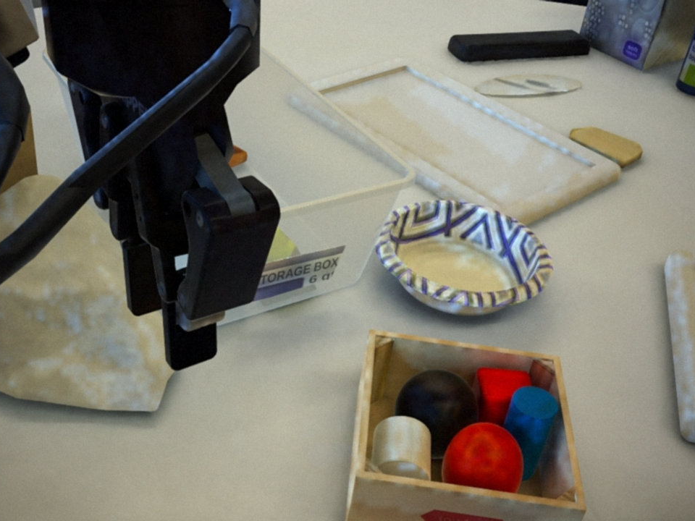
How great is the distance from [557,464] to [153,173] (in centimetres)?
35.0

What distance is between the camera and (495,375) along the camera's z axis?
0.592 meters

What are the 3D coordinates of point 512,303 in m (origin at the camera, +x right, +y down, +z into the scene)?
(0.129, 0.034, 0.683)

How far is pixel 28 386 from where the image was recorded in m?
0.579

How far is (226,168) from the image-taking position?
29.1 centimetres

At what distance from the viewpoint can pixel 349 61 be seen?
1.118 m

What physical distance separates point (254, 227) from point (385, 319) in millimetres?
430

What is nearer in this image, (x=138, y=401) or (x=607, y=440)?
(x=138, y=401)

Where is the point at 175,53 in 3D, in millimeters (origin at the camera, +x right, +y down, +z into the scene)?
(-55, -66, 272)

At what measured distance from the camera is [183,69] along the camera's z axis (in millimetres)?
275

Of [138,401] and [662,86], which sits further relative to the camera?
[662,86]

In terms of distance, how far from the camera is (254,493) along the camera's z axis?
550mm

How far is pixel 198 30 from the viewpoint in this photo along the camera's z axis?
27.1 centimetres

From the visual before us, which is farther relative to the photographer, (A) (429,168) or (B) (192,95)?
(A) (429,168)

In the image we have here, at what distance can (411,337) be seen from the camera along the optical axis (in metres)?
0.595

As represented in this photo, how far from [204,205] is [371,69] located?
2.727 feet

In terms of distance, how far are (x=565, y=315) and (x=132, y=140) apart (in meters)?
0.612
